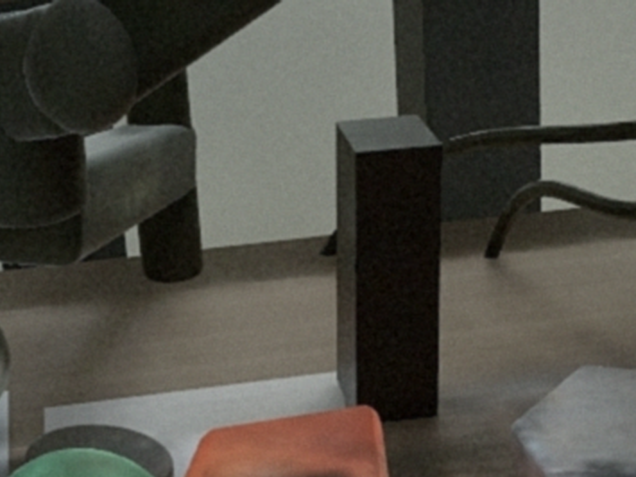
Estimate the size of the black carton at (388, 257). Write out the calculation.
Physical size ~ 13.5 cm
Endpoints: (388, 117), (388, 421)
Apparent size = 421 - 117 = 304 px
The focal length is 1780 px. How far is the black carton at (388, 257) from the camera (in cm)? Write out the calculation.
Distance from the camera = focal length * physical size / apparent size = 1780 * 13.5 / 304 = 79.0 cm
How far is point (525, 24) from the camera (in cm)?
206.2
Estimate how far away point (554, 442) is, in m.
0.71
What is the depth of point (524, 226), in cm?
105.7
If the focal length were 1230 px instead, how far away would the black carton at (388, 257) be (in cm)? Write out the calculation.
Distance from the camera = focal length * physical size / apparent size = 1230 * 13.5 / 304 = 54.6 cm
